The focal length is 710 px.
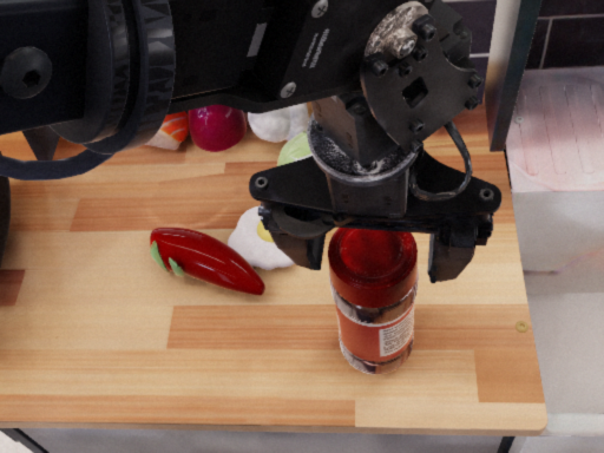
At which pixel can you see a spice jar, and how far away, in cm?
(360,342), 37.8 cm

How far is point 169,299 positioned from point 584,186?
283 millimetres

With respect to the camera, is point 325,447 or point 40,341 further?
point 325,447

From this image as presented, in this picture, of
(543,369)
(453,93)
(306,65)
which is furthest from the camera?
(543,369)

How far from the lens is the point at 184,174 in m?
0.51

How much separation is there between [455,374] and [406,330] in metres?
0.05

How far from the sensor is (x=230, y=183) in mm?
503

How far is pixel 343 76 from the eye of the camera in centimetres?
17.9

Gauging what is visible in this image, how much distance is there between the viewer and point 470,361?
0.41 m

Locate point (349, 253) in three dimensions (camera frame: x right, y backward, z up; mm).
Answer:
(23, -338, -13)

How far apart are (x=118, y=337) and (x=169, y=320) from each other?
0.03 metres

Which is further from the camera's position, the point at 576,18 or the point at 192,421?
the point at 576,18

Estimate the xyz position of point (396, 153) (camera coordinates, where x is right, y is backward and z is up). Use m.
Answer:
(0.032, -0.236, 0.024)

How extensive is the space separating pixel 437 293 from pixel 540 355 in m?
0.17

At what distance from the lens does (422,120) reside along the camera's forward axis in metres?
0.22

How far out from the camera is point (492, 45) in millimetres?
492

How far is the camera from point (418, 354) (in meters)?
0.41

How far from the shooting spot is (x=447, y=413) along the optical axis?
39.2 cm
